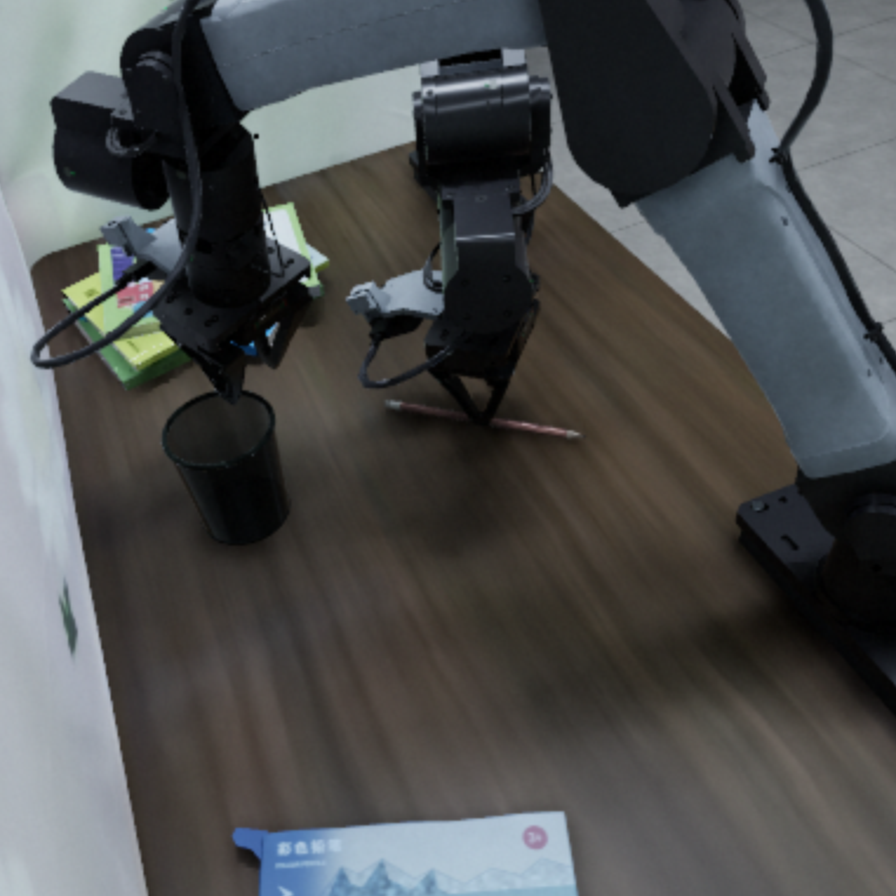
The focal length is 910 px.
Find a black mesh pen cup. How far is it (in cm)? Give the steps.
Position in the image: (224, 455)
Opposite edges: (201, 395), (270, 533)
Apparent span = √((270 − 201)² + (533 − 395)²) = 154 px
Actual span ≈ 12.4 cm
Distance from the camera = focal length × actual span / apparent span = 910 × 12.4 / 154 = 73.3 cm
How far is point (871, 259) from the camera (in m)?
2.049
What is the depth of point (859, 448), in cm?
48.2
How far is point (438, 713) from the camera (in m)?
0.614
